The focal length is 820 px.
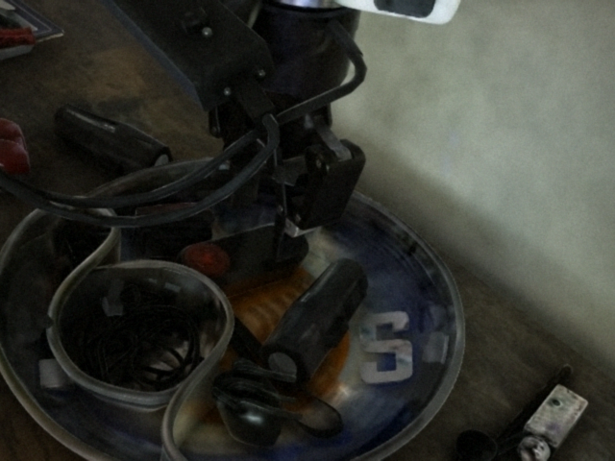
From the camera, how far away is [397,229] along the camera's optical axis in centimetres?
58.1

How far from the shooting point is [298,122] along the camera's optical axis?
465 mm

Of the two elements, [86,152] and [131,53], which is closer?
[86,152]

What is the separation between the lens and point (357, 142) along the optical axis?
68.9cm

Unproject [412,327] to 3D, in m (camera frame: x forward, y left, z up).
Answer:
(0.533, -0.068, -0.063)

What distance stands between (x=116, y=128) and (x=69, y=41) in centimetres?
21.2

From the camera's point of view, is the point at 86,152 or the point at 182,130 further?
the point at 182,130

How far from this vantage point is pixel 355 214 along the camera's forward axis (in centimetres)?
60.0

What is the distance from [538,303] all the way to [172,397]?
0.291 m

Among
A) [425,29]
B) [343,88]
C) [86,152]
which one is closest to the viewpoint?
[343,88]

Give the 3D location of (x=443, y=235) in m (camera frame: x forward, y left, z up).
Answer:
(0.651, -0.108, -0.004)

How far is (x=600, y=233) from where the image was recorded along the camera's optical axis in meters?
0.540

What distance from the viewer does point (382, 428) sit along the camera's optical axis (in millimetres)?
464

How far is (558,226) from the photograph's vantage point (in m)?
0.563

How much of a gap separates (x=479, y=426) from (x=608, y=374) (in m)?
0.126

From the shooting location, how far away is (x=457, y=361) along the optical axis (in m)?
0.481

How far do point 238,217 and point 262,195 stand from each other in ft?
0.083

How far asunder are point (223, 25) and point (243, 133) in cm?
14.5

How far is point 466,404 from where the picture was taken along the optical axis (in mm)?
520

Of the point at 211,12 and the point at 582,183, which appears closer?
the point at 211,12

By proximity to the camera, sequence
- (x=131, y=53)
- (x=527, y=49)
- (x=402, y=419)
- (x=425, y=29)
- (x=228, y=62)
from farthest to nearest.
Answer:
(x=131, y=53), (x=425, y=29), (x=527, y=49), (x=402, y=419), (x=228, y=62)

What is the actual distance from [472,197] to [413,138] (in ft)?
0.219

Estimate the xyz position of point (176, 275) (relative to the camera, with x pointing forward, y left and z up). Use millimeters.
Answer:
(513, 82, -28)
